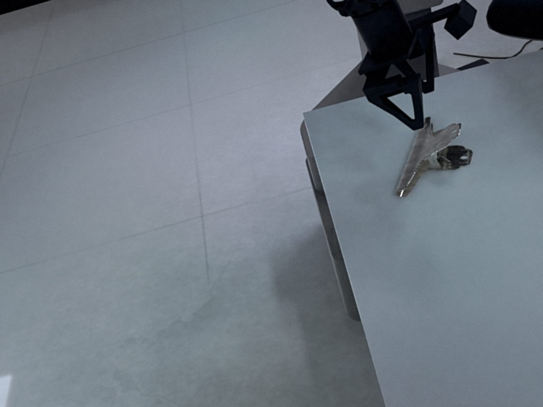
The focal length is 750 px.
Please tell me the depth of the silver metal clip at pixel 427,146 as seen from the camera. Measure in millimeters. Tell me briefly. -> Estimated at 1011mm.
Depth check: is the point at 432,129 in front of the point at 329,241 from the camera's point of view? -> Yes.
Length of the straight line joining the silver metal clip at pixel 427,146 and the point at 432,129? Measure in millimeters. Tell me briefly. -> Roughly 70mm.
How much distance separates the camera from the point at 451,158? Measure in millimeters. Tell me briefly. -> 1003mm or so.
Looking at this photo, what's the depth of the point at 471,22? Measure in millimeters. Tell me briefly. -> About 851mm.
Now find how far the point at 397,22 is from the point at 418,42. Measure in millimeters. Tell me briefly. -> Best guess: 40mm.
